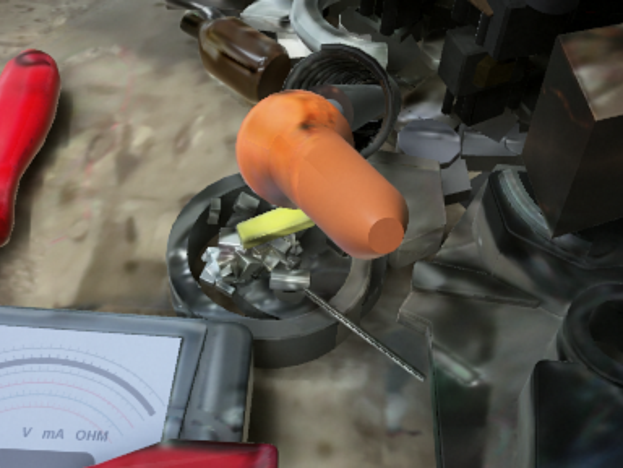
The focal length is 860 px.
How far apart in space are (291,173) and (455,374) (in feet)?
0.465

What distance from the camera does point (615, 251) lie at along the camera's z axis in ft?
1.043

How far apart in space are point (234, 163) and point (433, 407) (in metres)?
0.147

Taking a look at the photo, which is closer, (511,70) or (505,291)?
(505,291)

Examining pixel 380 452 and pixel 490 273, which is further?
pixel 490 273

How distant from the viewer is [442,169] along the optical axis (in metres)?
0.387

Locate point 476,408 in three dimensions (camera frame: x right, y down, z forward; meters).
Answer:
(0.059, 0.063, 0.311)

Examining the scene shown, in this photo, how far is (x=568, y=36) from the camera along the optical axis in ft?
0.963

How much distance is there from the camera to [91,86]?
0.420 meters

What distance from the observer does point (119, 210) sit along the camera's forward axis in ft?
1.222

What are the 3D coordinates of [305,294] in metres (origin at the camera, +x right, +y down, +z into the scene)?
(-0.002, 0.023, 0.321)

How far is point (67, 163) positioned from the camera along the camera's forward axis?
38.8cm

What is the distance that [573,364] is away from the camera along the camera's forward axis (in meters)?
0.295

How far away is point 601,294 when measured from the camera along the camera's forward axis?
310 millimetres

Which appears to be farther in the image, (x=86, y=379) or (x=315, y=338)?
(x=315, y=338)

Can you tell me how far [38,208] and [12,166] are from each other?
0.023 metres

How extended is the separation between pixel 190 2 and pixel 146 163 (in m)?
0.100
